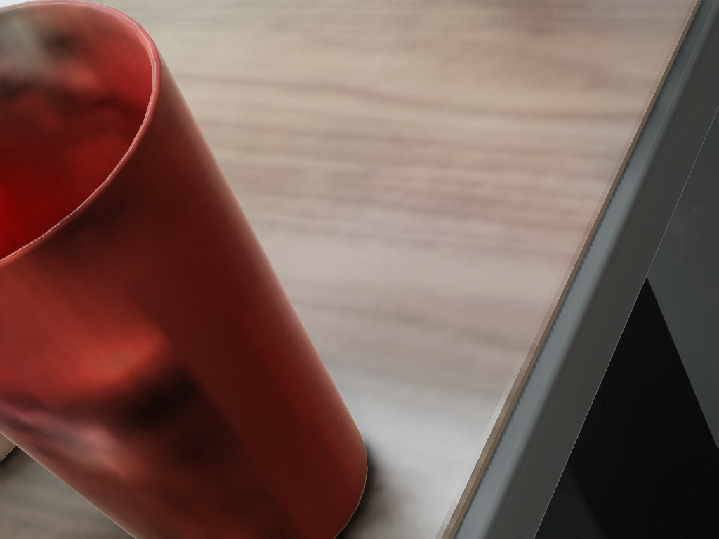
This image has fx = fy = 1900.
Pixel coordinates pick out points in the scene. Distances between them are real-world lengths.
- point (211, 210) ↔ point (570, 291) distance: 0.12 m.
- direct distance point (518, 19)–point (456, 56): 0.02 m.
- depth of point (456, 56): 0.55 m.
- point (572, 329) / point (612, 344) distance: 0.02 m.
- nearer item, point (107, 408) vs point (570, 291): Point (107, 408).
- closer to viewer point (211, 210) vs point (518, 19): Point (211, 210).
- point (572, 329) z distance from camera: 0.47 m.
